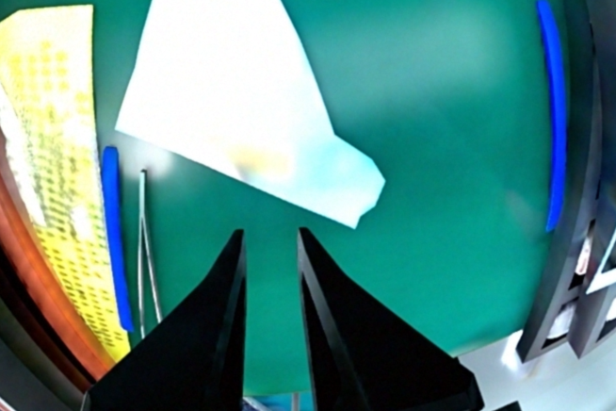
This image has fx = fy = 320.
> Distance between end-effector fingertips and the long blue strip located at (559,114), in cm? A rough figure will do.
15 cm
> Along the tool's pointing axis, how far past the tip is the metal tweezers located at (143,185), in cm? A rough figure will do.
4 cm
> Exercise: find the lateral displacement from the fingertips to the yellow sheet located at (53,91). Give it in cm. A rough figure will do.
left 10 cm
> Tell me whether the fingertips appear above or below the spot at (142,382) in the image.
above
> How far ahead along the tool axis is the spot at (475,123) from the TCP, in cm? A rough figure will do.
3 cm
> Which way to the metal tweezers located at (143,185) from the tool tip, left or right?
left
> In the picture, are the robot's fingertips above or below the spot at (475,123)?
below
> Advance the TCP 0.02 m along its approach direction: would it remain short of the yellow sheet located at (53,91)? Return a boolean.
true
